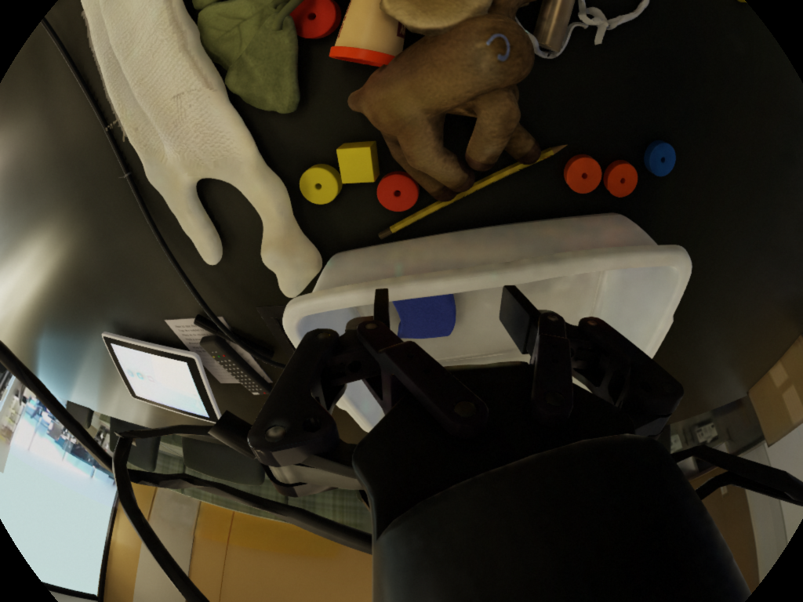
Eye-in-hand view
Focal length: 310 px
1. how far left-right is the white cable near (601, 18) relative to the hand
0.121 metres right
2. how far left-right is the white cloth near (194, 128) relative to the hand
0.194 metres left
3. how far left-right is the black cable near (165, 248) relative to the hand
0.293 metres left
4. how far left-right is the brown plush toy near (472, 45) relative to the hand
0.014 metres right
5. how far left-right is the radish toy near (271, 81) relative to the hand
0.118 metres left
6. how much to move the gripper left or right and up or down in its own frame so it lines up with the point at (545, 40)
0.079 metres right, 0.174 metres up
